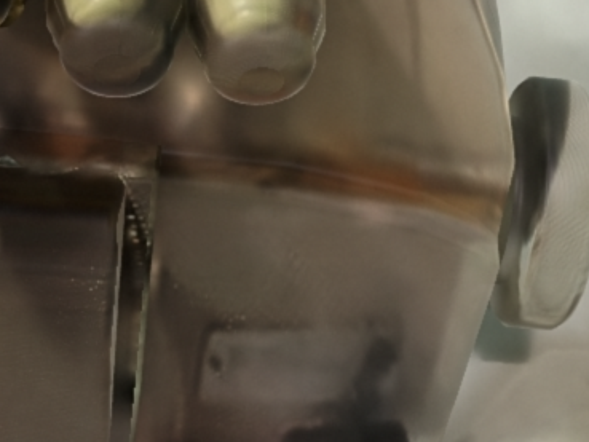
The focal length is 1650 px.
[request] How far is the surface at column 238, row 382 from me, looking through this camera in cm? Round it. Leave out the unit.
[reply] 46
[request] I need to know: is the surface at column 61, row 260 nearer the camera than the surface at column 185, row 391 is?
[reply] Yes
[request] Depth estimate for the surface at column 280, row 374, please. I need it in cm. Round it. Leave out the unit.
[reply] 46
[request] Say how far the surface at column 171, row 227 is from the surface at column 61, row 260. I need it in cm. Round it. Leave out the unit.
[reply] 4
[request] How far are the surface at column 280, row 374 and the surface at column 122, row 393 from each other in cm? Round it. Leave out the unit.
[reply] 4
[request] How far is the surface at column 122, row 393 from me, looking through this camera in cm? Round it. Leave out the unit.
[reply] 45
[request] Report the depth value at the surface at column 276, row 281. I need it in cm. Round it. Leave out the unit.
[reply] 43
